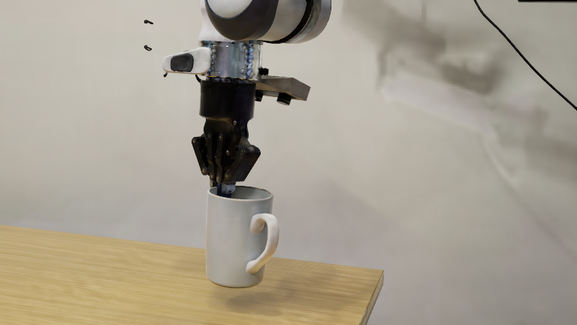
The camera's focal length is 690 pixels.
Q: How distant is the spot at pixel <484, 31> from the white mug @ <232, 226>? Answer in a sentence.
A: A string stretched from the white mug @ <232, 226> to the spot at pixel <484, 31> would measure 61 centimeters.
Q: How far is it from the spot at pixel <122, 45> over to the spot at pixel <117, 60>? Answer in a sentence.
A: The 3D distance between the spot at pixel <122, 45> and the spot at pixel <117, 60> comes to 3 centimeters.
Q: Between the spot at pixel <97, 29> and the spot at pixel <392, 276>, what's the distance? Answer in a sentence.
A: The spot at pixel <97, 29> and the spot at pixel <392, 276> are 76 centimeters apart.
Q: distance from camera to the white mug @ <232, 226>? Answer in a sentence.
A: The white mug @ <232, 226> has a depth from the camera of 89 centimeters.
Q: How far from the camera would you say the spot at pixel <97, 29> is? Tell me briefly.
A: The depth of the spot at pixel <97, 29> is 140 centimeters.
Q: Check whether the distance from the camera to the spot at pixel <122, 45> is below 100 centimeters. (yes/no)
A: No
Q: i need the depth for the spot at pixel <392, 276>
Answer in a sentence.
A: The distance between the lens and the spot at pixel <392, 276> is 131 centimeters.
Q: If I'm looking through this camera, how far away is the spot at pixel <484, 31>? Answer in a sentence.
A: The picture puts the spot at pixel <484, 31> at a depth of 121 centimeters.
